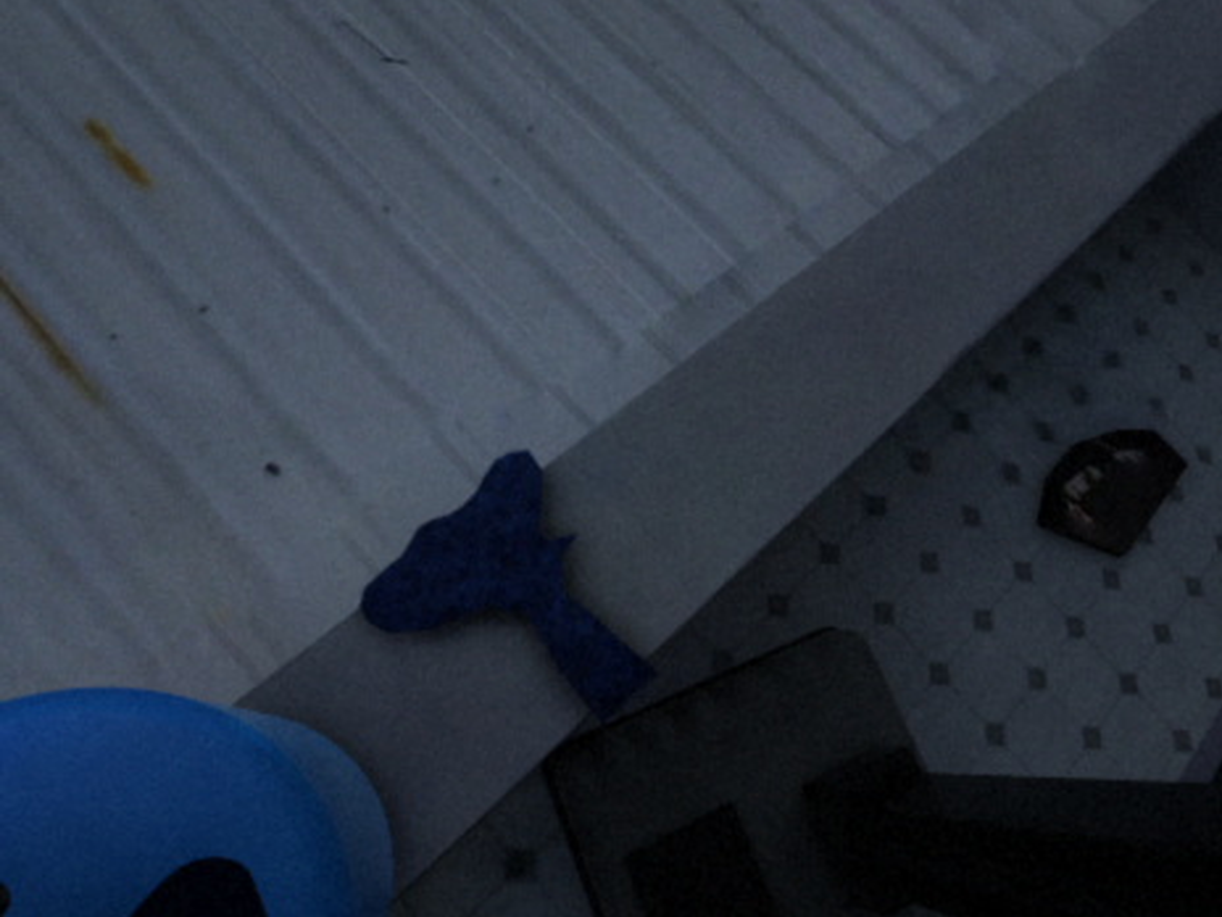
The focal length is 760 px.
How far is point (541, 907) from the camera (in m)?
1.041
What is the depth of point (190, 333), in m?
1.308
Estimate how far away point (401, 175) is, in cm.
153.4
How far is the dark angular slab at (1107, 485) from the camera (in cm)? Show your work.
Real size ~ 21.3 cm
Edge pixels: (1064, 456), (1153, 516)
Size in the image = sqrt((1153 - 1064)**2 + (516 - 456)**2) = 107 px
Depth = focal length * real size / size in the image = 760 * 21.3 / 107 = 151.3 cm
